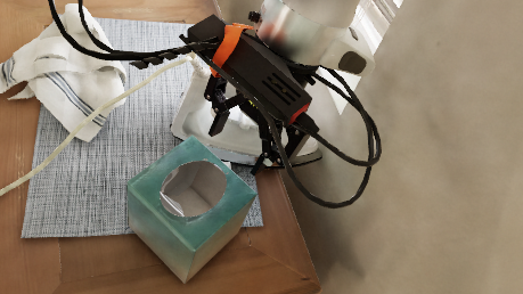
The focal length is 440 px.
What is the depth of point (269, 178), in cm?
71.5
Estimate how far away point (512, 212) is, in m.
0.40
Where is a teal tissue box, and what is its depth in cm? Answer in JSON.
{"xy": [195, 221], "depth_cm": 50.7}
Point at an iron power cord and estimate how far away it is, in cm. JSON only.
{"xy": [31, 174], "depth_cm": 58.7}
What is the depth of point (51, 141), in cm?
67.0
